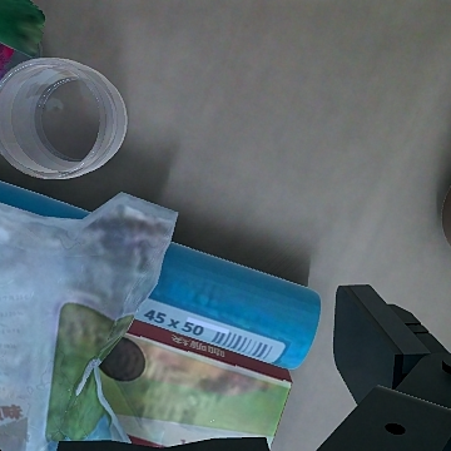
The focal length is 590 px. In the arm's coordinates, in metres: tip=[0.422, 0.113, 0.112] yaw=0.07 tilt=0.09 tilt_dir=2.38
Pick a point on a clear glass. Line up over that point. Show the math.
Clear glass: pixel (63, 142)
Where the gripper would land: (181, 201)
Offset right in the image: about -0.059 m
Offset up in the image: about 0.034 m
Image right, in the arm's axes = (cos(yaw), sin(yaw)) = (cos(0.07), sin(0.07)) = (0.998, 0.070)
Image up, in the arm's axes = (-sin(yaw), cos(yaw)) = (-0.070, 0.998)
Move = offset right * image right + offset up * image up = -0.059 * (0.998, 0.070) + 0.034 * (-0.070, 0.998) = (-0.061, 0.030) m
Goal = tip + move = (0.422, 0.113) + (-0.061, 0.030) = (0.361, 0.143) m
Length of the move = sqrt((-0.061)^2 + 0.030^2) = 0.068 m
Lined up before the move (within 0.02 m)? 0.068 >= 0.02, so no
